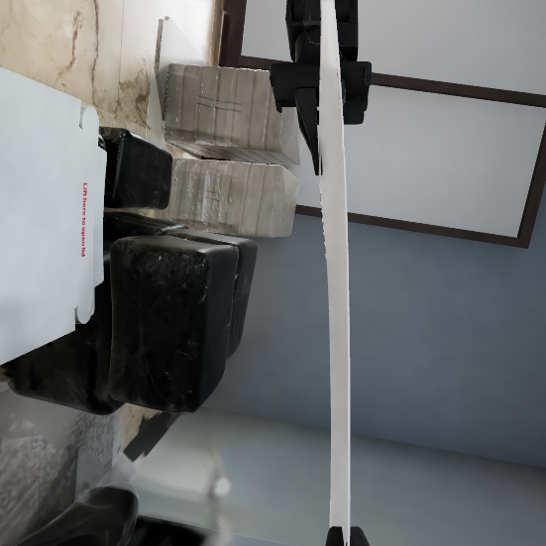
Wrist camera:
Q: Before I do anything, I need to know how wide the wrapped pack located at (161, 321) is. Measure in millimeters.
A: The real width of the wrapped pack located at (161, 321) is roughly 283 millimetres.
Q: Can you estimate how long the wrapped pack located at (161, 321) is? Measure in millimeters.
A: The true length of the wrapped pack located at (161, 321), not its pixel size, is 404 millimetres.
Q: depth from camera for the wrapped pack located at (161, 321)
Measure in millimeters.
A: The distance from the camera to the wrapped pack located at (161, 321) comes out to 847 millimetres.
